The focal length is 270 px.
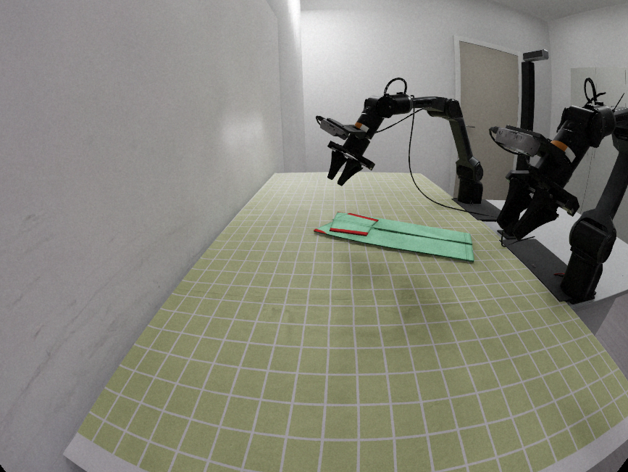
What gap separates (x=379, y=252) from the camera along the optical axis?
0.601 meters

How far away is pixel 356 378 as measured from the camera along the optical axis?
1.009 ft

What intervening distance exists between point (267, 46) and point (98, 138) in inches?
46.15

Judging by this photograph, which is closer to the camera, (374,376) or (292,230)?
(374,376)

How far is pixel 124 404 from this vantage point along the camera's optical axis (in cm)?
24.2

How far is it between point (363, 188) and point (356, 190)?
0.047m

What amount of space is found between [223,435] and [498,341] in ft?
1.310

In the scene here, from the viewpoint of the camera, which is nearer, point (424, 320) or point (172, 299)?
point (424, 320)

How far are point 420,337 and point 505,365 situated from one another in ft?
0.460

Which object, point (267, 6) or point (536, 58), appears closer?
point (536, 58)

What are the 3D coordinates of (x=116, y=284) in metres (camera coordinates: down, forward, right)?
(0.073, 0.316, -0.288)

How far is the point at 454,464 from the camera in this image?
0.597 feet

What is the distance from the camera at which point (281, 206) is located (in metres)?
0.904

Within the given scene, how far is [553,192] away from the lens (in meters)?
0.262

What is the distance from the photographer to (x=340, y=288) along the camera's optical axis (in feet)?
1.599

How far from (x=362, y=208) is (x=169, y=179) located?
59.8 cm

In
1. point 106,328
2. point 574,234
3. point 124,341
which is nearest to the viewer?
point 106,328

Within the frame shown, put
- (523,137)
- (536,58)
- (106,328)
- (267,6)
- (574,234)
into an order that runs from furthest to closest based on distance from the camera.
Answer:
(267,6), (536,58), (574,234), (106,328), (523,137)

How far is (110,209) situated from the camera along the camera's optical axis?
1.001 feet

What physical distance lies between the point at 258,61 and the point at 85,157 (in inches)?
38.61

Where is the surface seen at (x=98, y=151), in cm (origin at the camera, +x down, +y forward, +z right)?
(-11.2, 26.8, -29.1)

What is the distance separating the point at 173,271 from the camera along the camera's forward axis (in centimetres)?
47.9

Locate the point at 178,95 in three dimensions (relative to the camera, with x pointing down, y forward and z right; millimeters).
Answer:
(-286, 451, -278)
